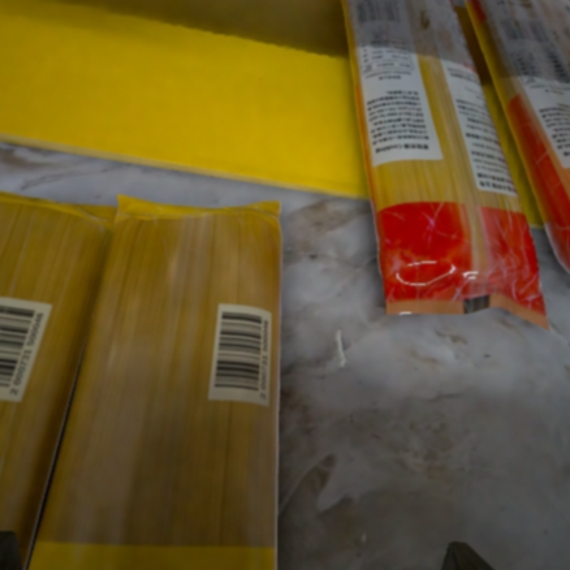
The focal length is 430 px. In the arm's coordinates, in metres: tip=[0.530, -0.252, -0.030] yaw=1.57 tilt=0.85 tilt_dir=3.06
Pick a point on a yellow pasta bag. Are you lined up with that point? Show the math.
Yellow pasta bag: at (202, 307)
Going straight down, the gripper lands at: (226, 542)
Error right in the picture: about -0.017 m
Error up in the picture: about 0.079 m
Picture right, in the arm's axes = (cos(yaw), sin(yaw)) = (cos(1.57), sin(1.57)) = (0.001, 1.000)
Picture up, in the arm's axes = (-sin(yaw), cos(yaw)) = (-1.000, 0.001)
Move = error right * picture right + error up * picture up = -0.017 * (0.001, 1.000) + 0.079 * (-1.000, 0.001) = (-0.079, -0.017) m
Target = tip + move = (0.530, -0.252) + (-0.079, -0.017) = (0.451, -0.269) m
Distance to move = sqrt((-0.079)^2 + (-0.017)^2) = 0.081 m
Lined up (within 0.02 m)? 0.081 >= 0.02, so no
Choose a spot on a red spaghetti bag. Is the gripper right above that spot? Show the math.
Red spaghetti bag: at (434, 197)
Going straight down, the gripper lands at: (226, 542)
Error right in the picture: about 0.088 m
Error up in the picture: about 0.147 m
Picture right, in the arm's axes = (cos(yaw), sin(yaw)) = (cos(1.57), sin(1.57)) = (0.001, 1.000)
Picture up, in the arm's axes = (-sin(yaw), cos(yaw)) = (-1.000, 0.001)
Move = error right * picture right + error up * picture up = 0.088 * (0.001, 1.000) + 0.147 * (-1.000, 0.001) = (-0.147, 0.088) m
Target = tip + move = (0.530, -0.252) + (-0.147, 0.088) = (0.383, -0.164) m
Distance to move = sqrt((-0.147)^2 + 0.088^2) = 0.171 m
Lined up (within 0.02 m)? 0.171 >= 0.02, so no
